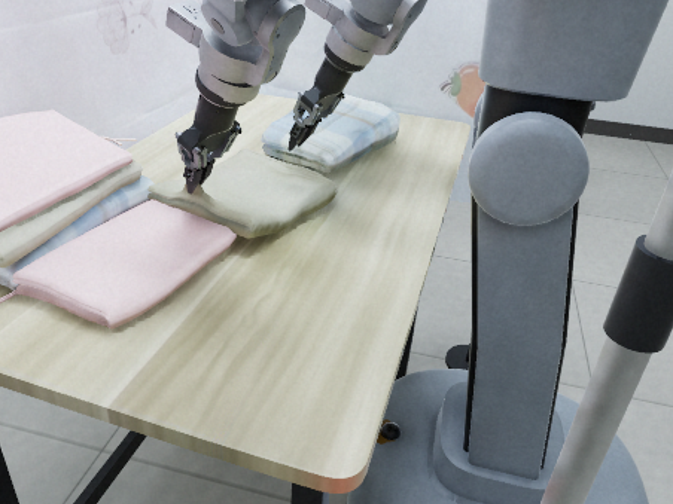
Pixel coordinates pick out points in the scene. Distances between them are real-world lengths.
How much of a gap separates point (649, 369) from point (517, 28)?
4.855ft

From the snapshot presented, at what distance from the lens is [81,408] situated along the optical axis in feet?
1.88

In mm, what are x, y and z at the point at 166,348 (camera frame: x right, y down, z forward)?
(-185, 105, 638)

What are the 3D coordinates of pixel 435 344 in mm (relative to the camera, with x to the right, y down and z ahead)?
(306, 287, 1851)

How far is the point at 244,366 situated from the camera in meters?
0.62

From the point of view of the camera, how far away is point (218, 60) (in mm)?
640

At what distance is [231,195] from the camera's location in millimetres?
899

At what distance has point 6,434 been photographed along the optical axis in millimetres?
1428

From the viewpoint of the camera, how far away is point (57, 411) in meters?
1.50

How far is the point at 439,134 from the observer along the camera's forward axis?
1.29m

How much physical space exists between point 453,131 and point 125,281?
85.4 centimetres

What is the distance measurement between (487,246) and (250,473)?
0.88 metres

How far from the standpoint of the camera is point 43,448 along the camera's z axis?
55.25 inches

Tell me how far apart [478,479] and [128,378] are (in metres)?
0.68

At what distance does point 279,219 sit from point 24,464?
3.234 feet

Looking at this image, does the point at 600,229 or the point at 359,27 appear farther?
the point at 600,229

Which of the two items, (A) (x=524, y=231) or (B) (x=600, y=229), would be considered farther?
(B) (x=600, y=229)

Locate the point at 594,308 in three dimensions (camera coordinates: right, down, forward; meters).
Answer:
(0.891, 0.196, 2.082)

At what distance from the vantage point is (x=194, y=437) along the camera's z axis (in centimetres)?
54.0

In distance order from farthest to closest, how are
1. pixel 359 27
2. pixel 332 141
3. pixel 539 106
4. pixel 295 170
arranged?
1. pixel 332 141
2. pixel 295 170
3. pixel 359 27
4. pixel 539 106

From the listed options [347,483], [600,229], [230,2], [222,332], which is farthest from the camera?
[600,229]

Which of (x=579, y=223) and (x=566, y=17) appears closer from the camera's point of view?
(x=566, y=17)

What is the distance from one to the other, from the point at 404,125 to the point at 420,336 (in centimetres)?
78.7
